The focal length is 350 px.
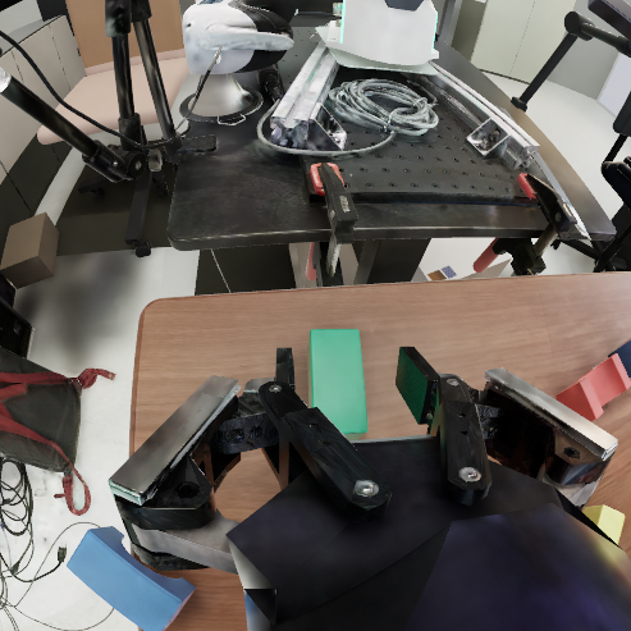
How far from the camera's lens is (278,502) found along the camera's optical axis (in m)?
0.073

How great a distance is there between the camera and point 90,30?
0.846m

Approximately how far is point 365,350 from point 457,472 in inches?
6.09

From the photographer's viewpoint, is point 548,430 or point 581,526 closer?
point 581,526

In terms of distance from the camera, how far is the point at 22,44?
815 mm

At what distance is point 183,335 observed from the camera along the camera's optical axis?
220mm

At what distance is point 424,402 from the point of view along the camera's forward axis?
0.134 m

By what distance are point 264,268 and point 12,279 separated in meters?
0.990

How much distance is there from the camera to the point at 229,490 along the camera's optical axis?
0.177 metres

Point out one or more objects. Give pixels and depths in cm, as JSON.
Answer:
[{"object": "small carton", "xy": [21, 268], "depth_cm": 96.4}, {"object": "blue arch block", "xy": [156, 608], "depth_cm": 11.6}, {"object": "headset", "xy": [264, 30], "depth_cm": 28.5}, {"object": "grey rucksack", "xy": [41, 419], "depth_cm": 70.7}]

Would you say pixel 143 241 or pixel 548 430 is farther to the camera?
pixel 143 241

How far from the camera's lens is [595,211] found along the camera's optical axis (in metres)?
0.395

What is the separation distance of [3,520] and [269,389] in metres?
1.218

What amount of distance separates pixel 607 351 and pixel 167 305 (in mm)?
368

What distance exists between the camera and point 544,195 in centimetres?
34.2

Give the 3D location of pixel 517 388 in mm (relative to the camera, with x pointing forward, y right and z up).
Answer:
(110, 72, -26)

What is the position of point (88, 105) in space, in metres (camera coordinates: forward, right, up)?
(0.868, -0.756, 0.710)

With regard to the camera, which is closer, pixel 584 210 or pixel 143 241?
pixel 584 210
